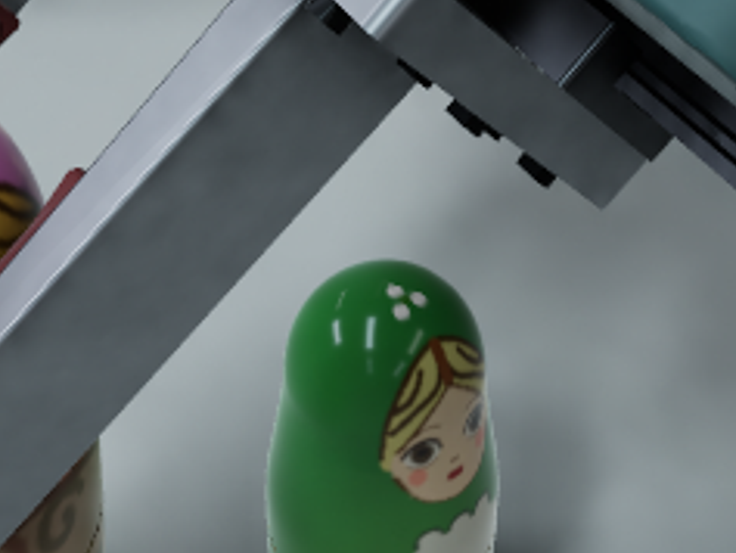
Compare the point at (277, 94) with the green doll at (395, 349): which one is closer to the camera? the point at (277, 94)
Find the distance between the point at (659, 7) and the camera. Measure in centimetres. around 12.6 cm
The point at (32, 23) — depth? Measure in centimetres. around 40.0 cm
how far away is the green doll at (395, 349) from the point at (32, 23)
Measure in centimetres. around 18.7 cm
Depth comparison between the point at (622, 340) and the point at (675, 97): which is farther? the point at (622, 340)
